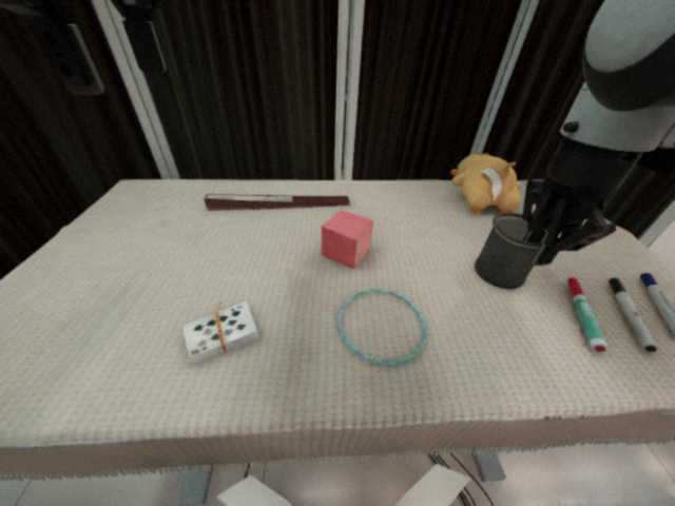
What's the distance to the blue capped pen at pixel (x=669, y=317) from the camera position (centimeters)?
42.9 cm

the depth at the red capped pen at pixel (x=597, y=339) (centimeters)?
38.7 cm

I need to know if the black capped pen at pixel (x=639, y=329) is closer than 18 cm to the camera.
no

